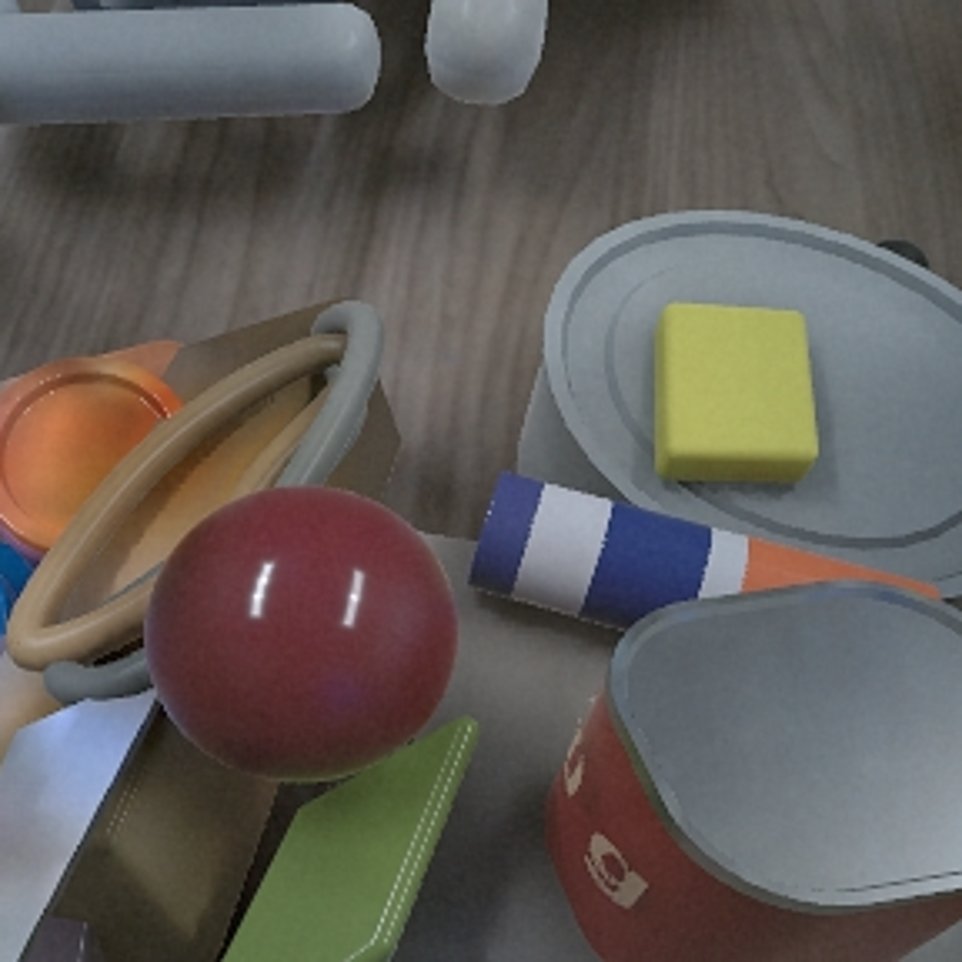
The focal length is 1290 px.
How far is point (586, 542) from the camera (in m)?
0.260
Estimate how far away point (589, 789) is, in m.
0.222
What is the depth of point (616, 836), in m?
0.213
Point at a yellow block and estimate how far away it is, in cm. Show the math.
Pixel: (723, 409)
Edges: (655, 392), (810, 392)
Size in the image = 810 − 655 = 155 px
Physical size ≈ 3.5 cm
Depth = focal length × physical size ÷ size in the image = 1290 × 3.5 ÷ 155 = 29.1 cm
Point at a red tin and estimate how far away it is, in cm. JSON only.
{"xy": [759, 713], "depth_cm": 20.1}
